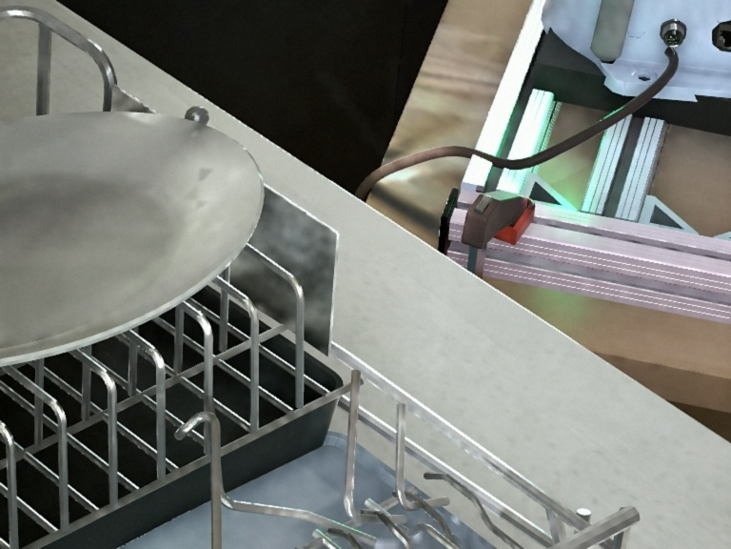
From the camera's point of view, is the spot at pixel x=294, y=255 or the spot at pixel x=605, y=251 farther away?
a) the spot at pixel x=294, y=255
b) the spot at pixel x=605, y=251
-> b
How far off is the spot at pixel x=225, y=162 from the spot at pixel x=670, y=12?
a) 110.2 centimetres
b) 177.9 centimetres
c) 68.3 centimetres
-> c
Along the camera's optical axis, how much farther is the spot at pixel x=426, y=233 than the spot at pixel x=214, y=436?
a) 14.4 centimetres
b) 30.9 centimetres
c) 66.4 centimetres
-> c
